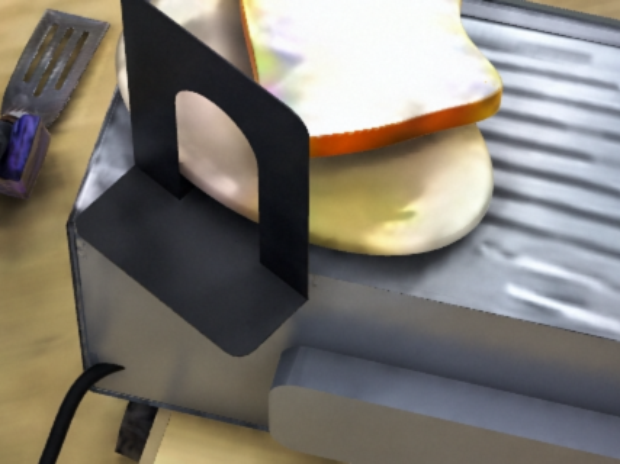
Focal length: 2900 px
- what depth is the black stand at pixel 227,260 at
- It's about 145 centimetres away.
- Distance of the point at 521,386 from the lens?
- 149 centimetres.
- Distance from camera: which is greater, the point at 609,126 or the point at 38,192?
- It would be the point at 38,192.
